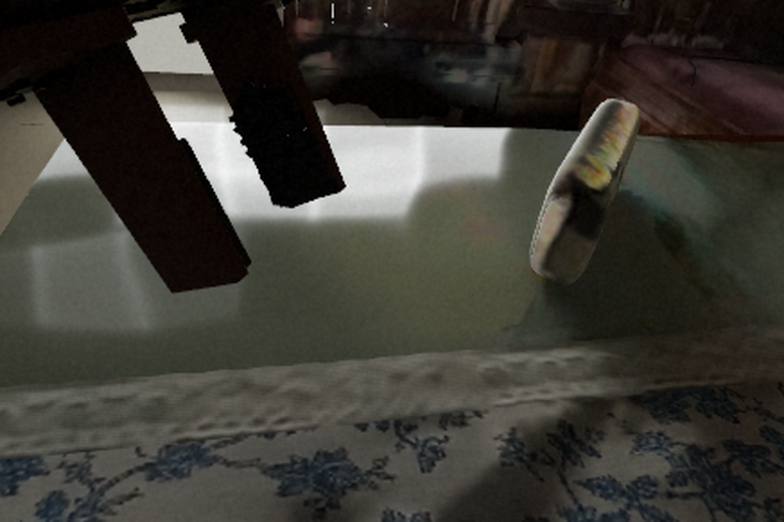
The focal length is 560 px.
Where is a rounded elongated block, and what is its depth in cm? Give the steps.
Location: (589, 201)
Endpoints: (554, 178), (613, 200)
Size in the image = √((613 − 554)² + (200 − 178)²) = 63 px
Actual size ≈ 3.9 cm
Depth = focal length × actual size / size in the image = 560 × 3.9 / 63 = 34.7 cm
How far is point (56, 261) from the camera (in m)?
0.336
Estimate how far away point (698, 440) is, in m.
0.266
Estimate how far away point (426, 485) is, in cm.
23.4
